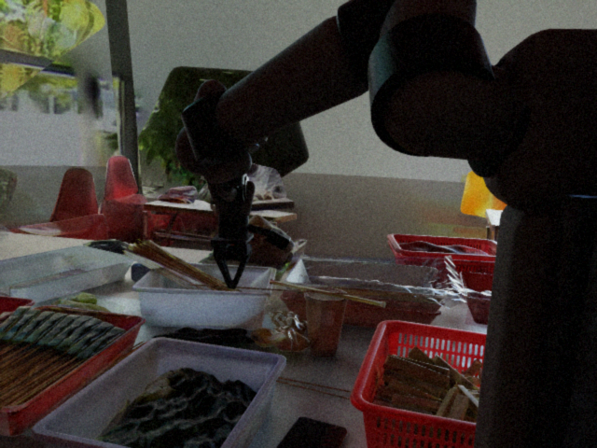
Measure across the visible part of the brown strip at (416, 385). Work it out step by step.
True size ≈ 8.9 cm
Edge pixels: (383, 374), (440, 393)
Size in pixels = √((440 - 383)² + (393 - 374)²) = 60 px
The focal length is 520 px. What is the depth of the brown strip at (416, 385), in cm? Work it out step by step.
Depth = focal length × true size / size in pixels = 520 × 8.9 / 60 = 77.1 cm
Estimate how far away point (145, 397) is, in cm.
79.9
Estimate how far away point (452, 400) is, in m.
0.757
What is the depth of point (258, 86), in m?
0.529
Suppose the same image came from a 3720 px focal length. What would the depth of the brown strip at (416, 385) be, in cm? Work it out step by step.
Depth = focal length × true size / size in pixels = 3720 × 8.9 / 60 = 551.8 cm
